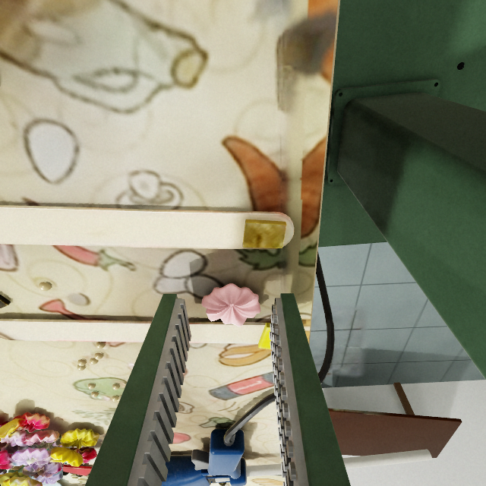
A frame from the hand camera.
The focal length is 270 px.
(1) How wide is the gold rectangular tile at (276, 229) where the fingers would close on it? Reply in plain English.
Solution: My estimate is 1.3 centimeters.
(2) Range to the wooden stick at (68, 219)? Reply in plain English.
Solution: Looks like 8.9 centimeters.
(3) How wide do my fingers need to spread to hold the pink flower at (235, 299)? Reply in plain English.
Solution: It's about 2.4 centimeters across.
(4) the depth at the yellow petal at (14, 424)? Reply in plain English.
Solution: Looks like 16.7 centimeters.
(5) What's nearer the camera in this picture, the gold rectangular tile at (276, 229) or the black power cord at (326, 361)? Reply in plain English.
Solution: The gold rectangular tile is closest.
(6) What's the length of the vector from the gold rectangular tile at (276, 229) to the wooden stick at (68, 219)? Reply in plain English.
Solution: It's about 6.8 centimeters.
